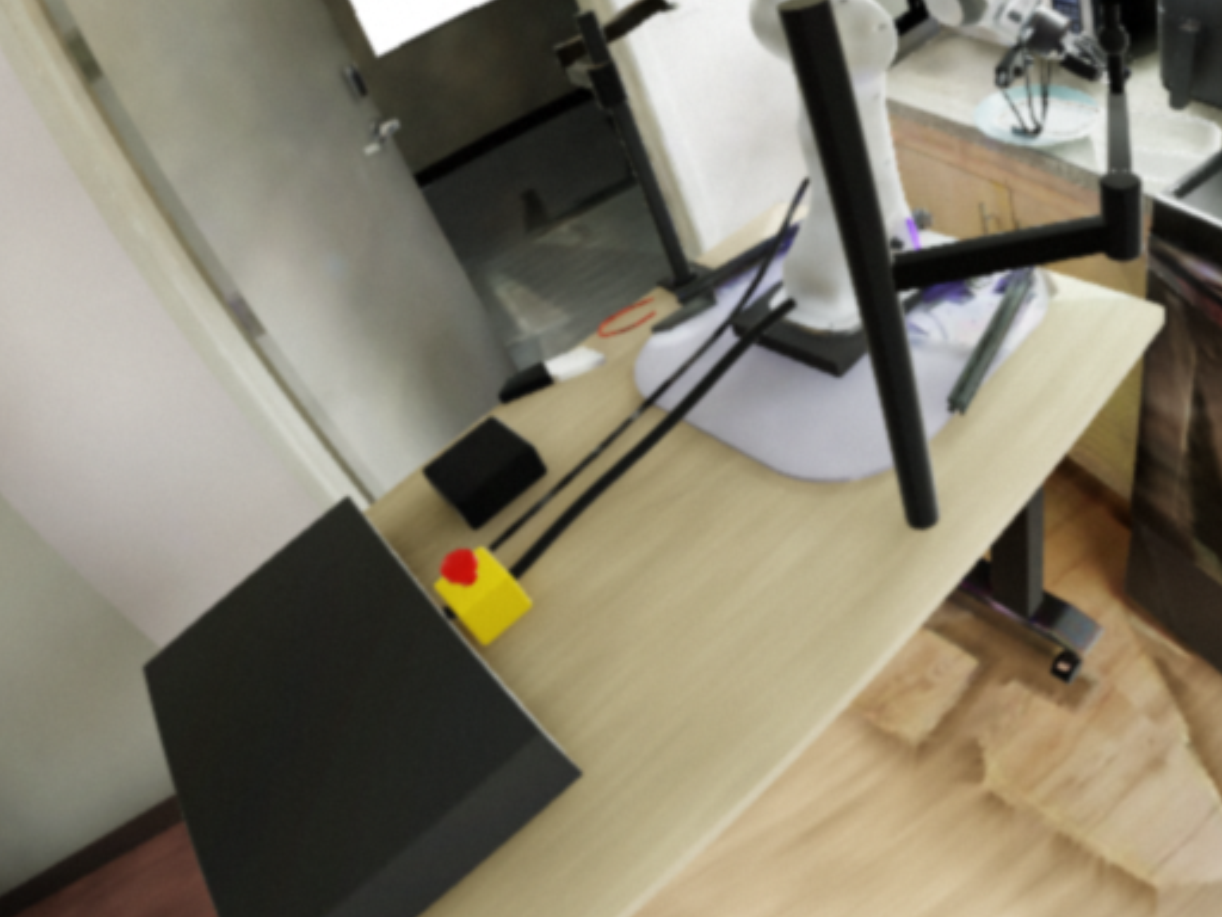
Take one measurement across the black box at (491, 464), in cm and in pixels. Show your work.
Actual span ≈ 12.2 cm
Endpoints: (446, 502), (525, 438)
Span in the image = √((525 - 446)² + (502 - 438)²) = 102 px
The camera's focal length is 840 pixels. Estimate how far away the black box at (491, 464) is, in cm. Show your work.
Depth = focal length × actual span / span in the image = 840 × 12.2 / 102 = 100.5 cm
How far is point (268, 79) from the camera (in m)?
1.647
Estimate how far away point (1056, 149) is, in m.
1.234
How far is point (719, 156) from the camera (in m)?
1.643
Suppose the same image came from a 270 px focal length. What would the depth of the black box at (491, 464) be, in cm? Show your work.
Depth = focal length × actual span / span in the image = 270 × 12.2 / 102 = 32.3 cm
